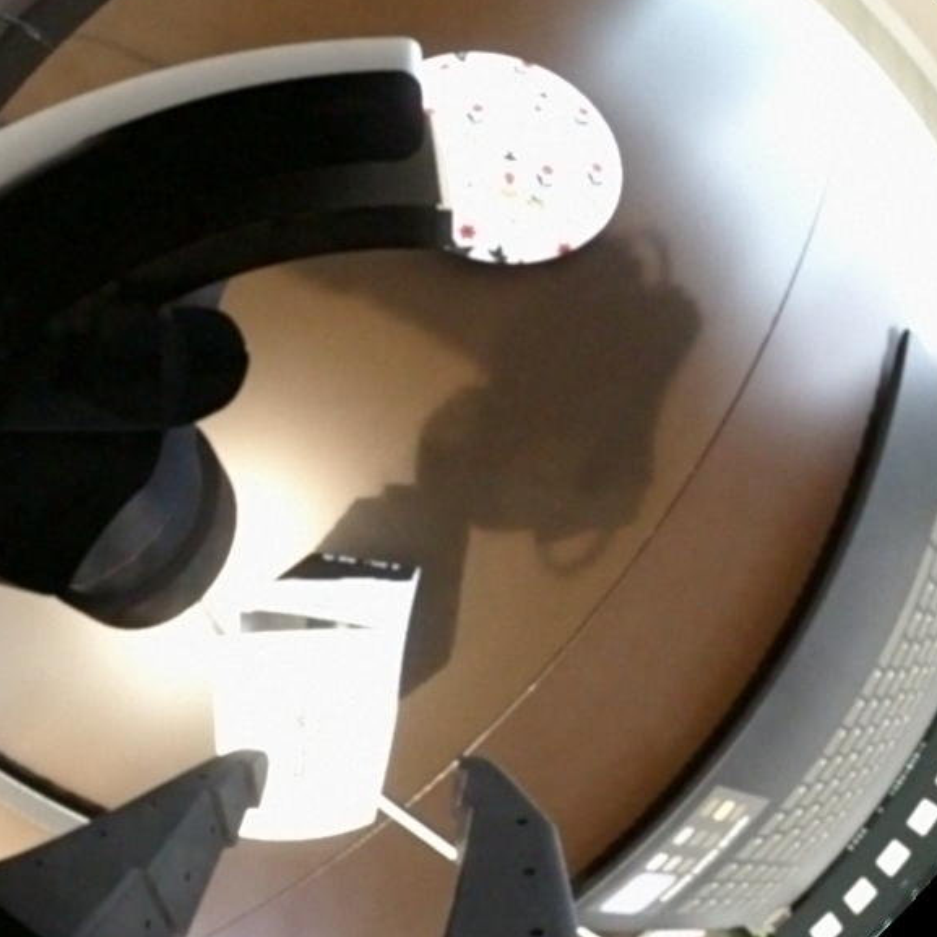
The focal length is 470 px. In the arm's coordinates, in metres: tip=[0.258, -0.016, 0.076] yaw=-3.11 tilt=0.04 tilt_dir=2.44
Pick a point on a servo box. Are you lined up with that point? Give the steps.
Servo box: at (307, 692)
Going straight down, the gripper lands at: (364, 708)
Error right in the image ≈ -0.011 m
Error up in the image ≈ 0.006 m
Image right, in the arm's axes = (cos(yaw), sin(yaw)) = (cos(-3.11), sin(-3.11)) = (-1.000, -0.032)
Image up, in the arm's axes = (-sin(yaw), cos(yaw)) = (0.032, -1.000)
Move = error right · image right + error up · image up = -0.011 · (-1.000, -0.032) + 0.006 · (0.032, -1.000) = (0.011, -0.006) m
Goal = tip + move = (0.258, -0.016) + (0.011, -0.006) = (0.269, -0.022) m
Distance to move = √(0.011² + (-0.006)²) = 0.013 m
Lined up (within 0.02 m)? 0.013 < 0.02, so yes
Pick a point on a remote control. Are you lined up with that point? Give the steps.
Remote control: at (54, 806)
Going straight down, the gripper lands at: (364, 708)
Error right in the image ≈ -0.168 m
Error up in the image ≈ -0.129 m
Image right, in the arm's axes = (cos(yaw), sin(yaw)) = (cos(-3.11), sin(-3.11)) = (-1.000, -0.032)
Image up, in the arm's axes = (-sin(yaw), cos(yaw)) = (0.032, -1.000)
Move = error right · image right + error up · image up = -0.168 · (-1.000, -0.032) + (-0.129) · (0.032, -1.000) = (0.164, 0.134) m
Goal = tip + move = (0.258, -0.016) + (0.164, 0.134) = (0.422, 0.118) m
Distance to move = √(0.164² + 0.134²) = 0.212 m
Lined up (within 0.02 m)? 0.212 ≥ 0.02, so no
